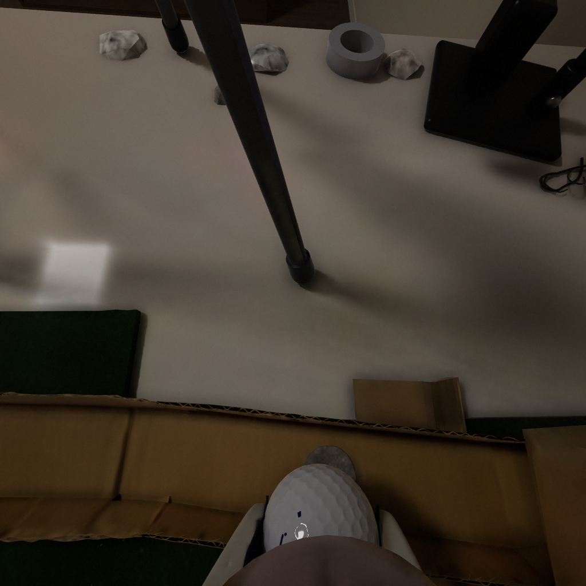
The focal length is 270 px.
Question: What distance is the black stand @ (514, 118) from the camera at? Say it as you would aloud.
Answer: two hundred seventy-three millimetres

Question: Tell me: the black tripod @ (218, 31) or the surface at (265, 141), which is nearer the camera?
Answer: the black tripod @ (218, 31)

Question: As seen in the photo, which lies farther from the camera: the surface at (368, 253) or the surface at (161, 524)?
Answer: the surface at (368, 253)

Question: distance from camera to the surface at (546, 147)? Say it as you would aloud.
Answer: two hundred sixty-four millimetres

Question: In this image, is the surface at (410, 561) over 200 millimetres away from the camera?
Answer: no

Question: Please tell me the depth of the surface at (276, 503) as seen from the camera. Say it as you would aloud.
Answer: ninety-eight millimetres

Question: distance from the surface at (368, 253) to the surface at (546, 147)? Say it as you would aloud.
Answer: two hundred fourteen millimetres

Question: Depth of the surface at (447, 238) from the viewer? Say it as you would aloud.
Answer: two hundred thirty-nine millimetres

